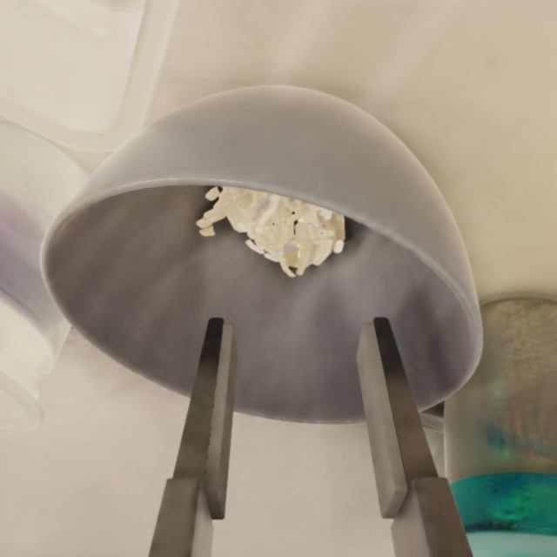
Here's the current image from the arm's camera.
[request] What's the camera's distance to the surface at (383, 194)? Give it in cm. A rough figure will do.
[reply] 10 cm
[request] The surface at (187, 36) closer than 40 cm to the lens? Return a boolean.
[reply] True
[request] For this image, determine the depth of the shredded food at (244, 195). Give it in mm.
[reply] 190 mm
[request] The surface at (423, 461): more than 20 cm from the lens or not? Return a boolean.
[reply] False
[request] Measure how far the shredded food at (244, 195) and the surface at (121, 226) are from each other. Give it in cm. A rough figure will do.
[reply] 5 cm
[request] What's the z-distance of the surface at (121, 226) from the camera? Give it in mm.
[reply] 180 mm
